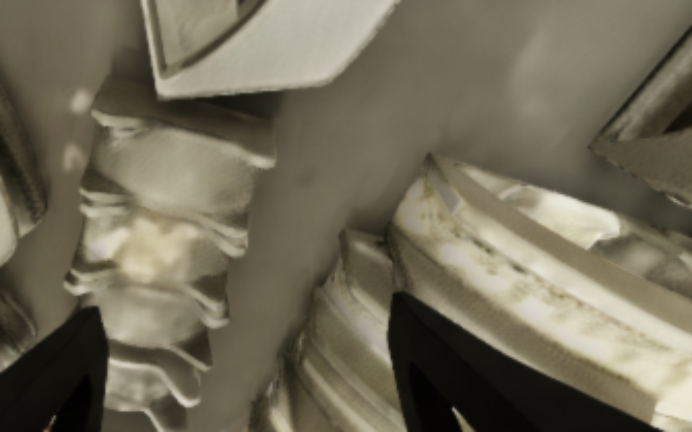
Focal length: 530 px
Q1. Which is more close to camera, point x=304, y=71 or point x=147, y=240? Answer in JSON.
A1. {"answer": "point x=304, y=71"}

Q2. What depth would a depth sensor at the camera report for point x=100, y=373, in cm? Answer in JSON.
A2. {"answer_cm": 10.3}

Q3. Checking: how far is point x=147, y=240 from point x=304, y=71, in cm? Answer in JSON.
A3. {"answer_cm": 7.5}

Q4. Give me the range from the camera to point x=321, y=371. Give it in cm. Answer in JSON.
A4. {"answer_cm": 18.8}

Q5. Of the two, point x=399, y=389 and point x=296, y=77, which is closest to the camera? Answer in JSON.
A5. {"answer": "point x=399, y=389"}

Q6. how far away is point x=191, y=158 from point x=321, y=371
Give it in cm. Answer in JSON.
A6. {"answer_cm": 8.8}

